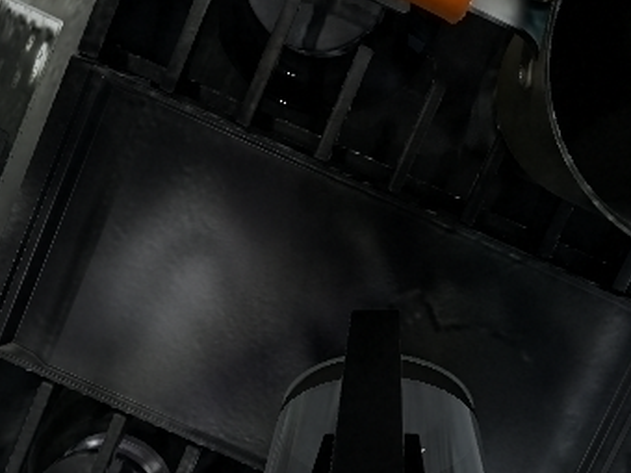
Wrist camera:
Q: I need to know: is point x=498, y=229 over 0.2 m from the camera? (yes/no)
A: Yes
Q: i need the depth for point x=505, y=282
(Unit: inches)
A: 9.7 in
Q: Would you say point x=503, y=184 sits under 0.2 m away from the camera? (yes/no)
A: No
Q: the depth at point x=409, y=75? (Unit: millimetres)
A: 278 mm
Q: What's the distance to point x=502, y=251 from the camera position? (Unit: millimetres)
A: 238 mm
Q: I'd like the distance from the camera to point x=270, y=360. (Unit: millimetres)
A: 304 mm
